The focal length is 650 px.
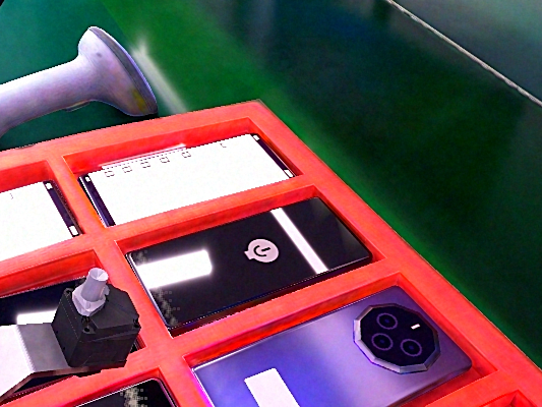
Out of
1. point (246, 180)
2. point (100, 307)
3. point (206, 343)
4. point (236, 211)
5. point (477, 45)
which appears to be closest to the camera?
point (100, 307)

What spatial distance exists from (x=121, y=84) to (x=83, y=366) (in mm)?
393

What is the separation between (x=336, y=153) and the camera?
62.7 cm

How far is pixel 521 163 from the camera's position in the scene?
2.120ft

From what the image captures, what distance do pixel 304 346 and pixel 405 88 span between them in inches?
16.76

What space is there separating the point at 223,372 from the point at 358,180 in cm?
26.9

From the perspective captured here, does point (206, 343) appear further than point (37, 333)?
Yes

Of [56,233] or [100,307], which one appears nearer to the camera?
[100,307]

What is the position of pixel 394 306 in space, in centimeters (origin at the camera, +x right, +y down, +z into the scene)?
(8.3, 6.9, 43.7)

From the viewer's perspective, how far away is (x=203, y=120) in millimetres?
577

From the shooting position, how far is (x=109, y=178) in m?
0.515

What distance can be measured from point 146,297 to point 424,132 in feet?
1.238

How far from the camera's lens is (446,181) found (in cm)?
60.9

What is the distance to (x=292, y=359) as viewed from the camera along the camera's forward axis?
396 mm

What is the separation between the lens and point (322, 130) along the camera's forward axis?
2.152 feet

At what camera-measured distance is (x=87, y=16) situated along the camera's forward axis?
806 millimetres

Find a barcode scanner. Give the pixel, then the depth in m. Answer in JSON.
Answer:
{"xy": [112, 69], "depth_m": 0.582}

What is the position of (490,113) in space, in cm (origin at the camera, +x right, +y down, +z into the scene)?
(24.2, -9.9, 71.7)
